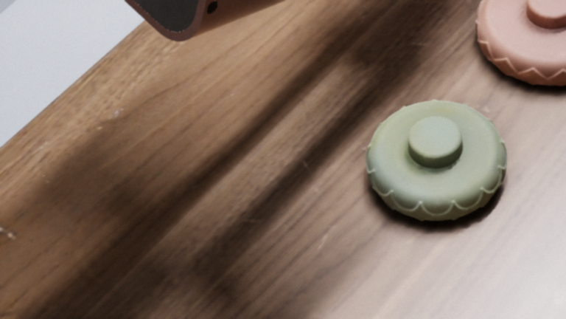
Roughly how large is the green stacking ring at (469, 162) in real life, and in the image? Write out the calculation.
True span ≈ 6.5 cm
Edges: (365, 160), (506, 160)
Span in the image = 506 − 365 = 141 px
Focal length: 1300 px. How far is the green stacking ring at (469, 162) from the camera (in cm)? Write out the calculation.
Distance from the camera = focal length × true span / span in the image = 1300 × 6.5 / 141 = 59.9 cm
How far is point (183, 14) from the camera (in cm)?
46.9
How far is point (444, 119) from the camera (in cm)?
60.3
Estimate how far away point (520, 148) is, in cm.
62.0
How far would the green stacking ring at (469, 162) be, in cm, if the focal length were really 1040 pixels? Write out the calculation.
Distance from the camera = focal length × true span / span in the image = 1040 × 6.5 / 141 = 47.9 cm
